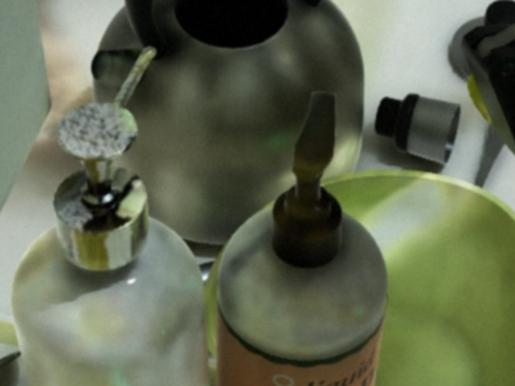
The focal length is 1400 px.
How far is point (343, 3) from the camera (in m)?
1.079
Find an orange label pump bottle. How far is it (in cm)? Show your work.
Location: (331, 328)
Edges: (216, 345), (378, 354)
Apparent span = √((378 − 216)² + (354 − 345)²) = 162 px
Real span ≈ 6.5 cm
Distance from the camera = focal length × real span / apparent span = 1400 × 6.5 / 162 = 56.2 cm
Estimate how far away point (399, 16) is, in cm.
107.0
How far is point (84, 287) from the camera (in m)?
0.502
